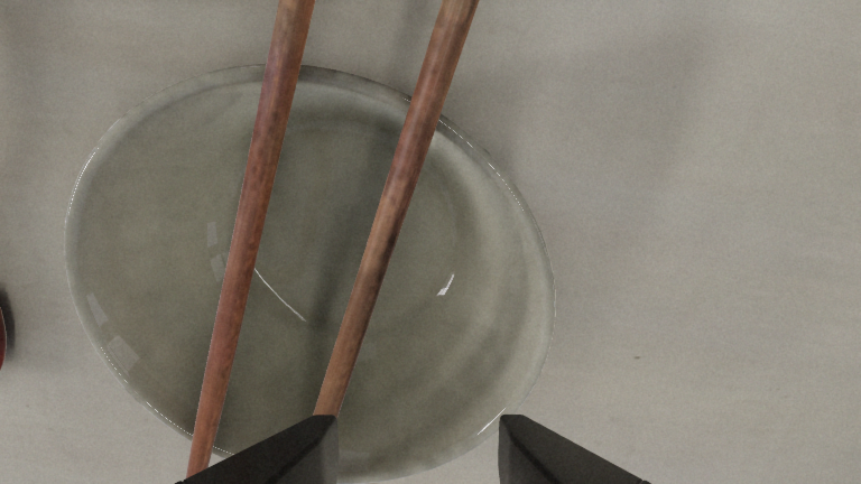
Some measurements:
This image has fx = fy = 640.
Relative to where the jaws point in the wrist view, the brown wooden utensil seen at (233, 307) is 2 mm up.
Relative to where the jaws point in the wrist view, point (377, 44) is 64 mm up.
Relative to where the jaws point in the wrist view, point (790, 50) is 62 mm up.
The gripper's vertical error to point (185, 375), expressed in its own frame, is 33 mm down.
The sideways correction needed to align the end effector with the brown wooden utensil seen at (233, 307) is 47 mm left.
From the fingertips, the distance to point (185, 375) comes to 111 mm.
